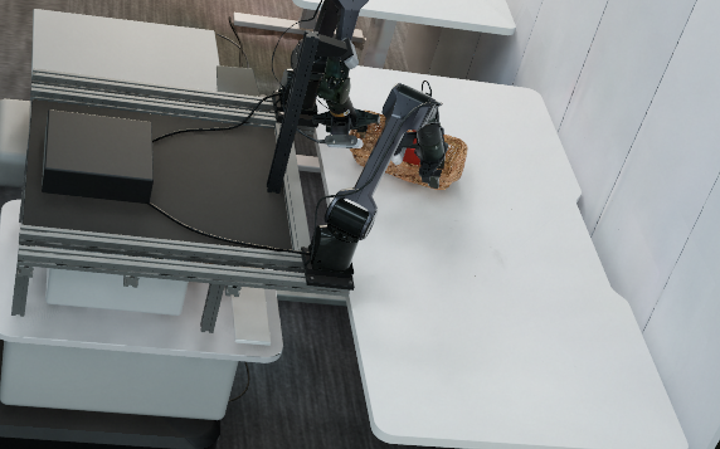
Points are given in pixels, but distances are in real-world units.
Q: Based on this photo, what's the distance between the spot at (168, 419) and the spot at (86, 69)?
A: 1.17 m
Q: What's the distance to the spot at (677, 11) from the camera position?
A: 3.32 m
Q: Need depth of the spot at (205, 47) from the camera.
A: 4.38 m
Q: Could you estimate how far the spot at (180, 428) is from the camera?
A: 3.48 m
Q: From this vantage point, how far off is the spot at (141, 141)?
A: 3.26 m
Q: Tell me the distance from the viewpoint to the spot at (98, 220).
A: 3.11 m
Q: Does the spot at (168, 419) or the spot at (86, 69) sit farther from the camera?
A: the spot at (86, 69)
